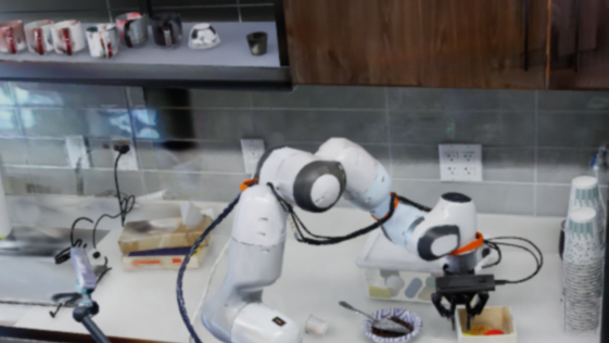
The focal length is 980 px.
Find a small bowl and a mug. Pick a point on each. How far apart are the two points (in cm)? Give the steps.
Small bowl: at (204, 34), depth: about 257.9 cm
Mug: at (12, 38), depth: about 267.8 cm
Difference in the image plane: about 53.0 cm
Depth difference = 267.8 - 257.9 = 9.9 cm
Total distance = sqrt(difference in the image plane^2 + depth difference^2) = sqrt(53.0^2 + 9.9^2) = 53.9 cm
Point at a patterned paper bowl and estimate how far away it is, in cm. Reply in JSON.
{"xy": [391, 315], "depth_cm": 253.2}
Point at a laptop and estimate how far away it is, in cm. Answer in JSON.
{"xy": [46, 284], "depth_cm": 292.8}
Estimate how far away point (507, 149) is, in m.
2.67
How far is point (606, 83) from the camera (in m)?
2.15
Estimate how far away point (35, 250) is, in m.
3.18
